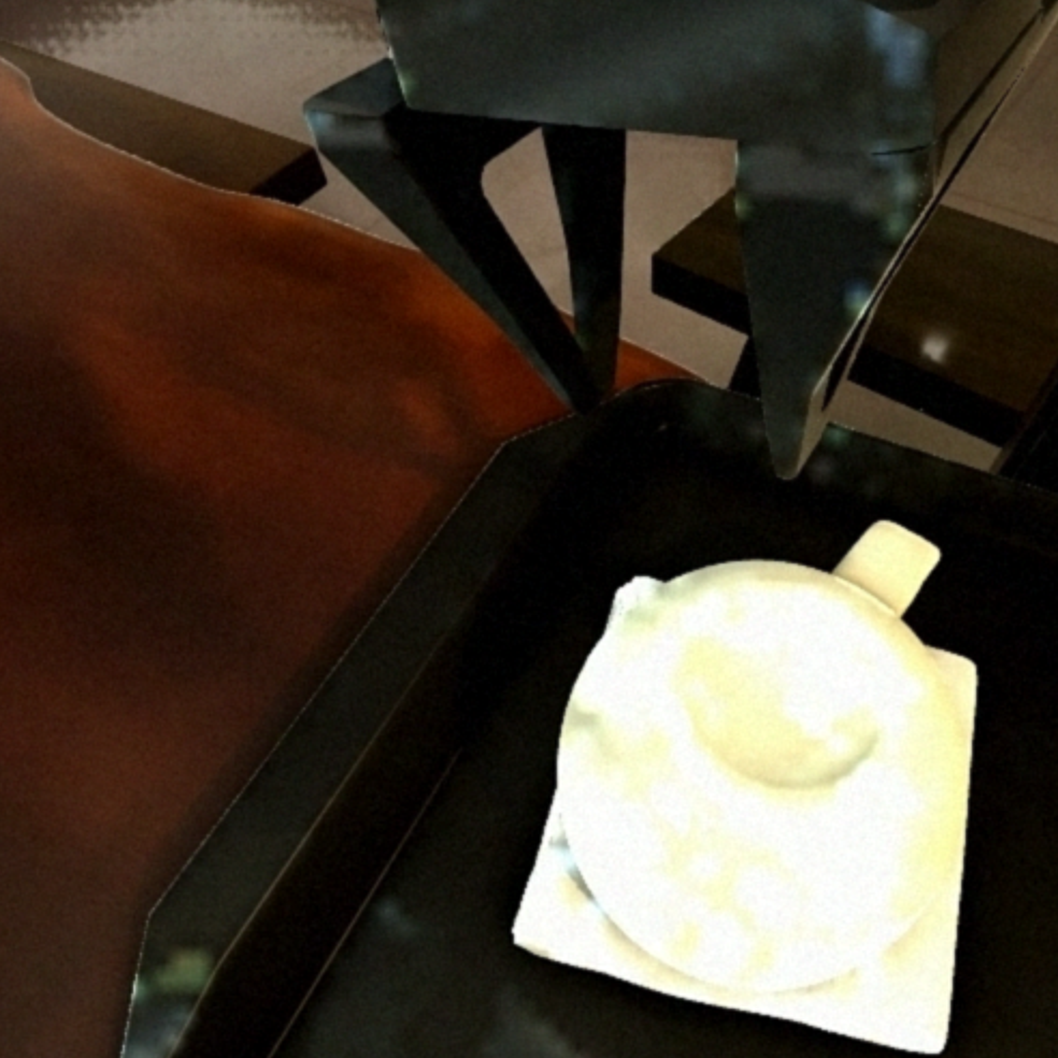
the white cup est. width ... 9 cm
